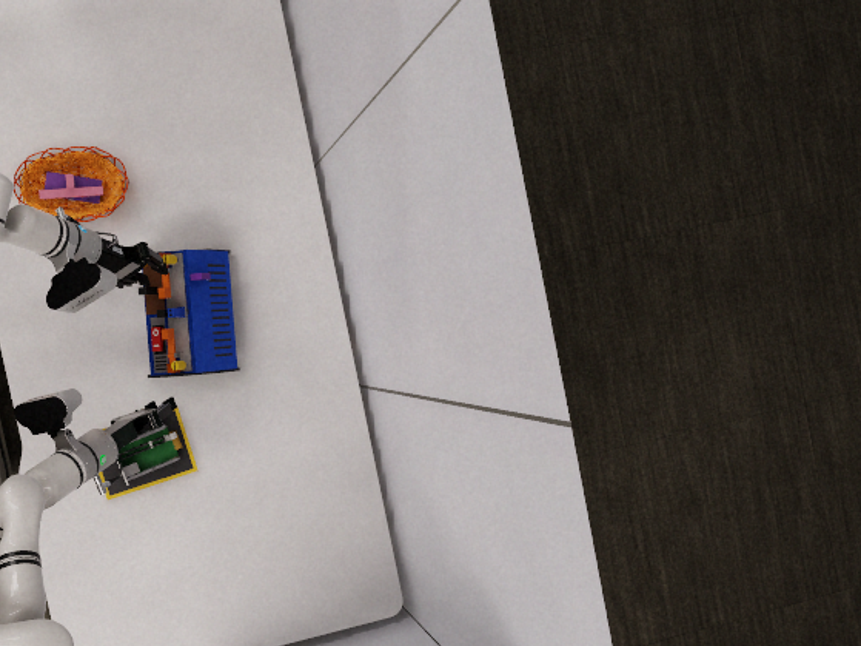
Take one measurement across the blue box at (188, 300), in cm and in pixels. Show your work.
Physical span ≈ 19.3 cm
Endpoints: (185, 250), (194, 374)
Span in pixels = sqrt((194 - 185)^2 + (374 - 250)^2) = 124 px
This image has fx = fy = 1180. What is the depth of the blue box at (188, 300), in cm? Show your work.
Depth = focal length * physical span / span in pixels = 1180 * 19.3 / 124 = 183.7 cm
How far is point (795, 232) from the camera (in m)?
3.019
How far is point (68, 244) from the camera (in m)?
1.608
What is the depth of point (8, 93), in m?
1.908
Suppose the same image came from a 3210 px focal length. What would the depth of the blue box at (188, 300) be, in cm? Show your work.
Depth = focal length * physical span / span in pixels = 3210 * 19.3 / 124 = 499.6 cm
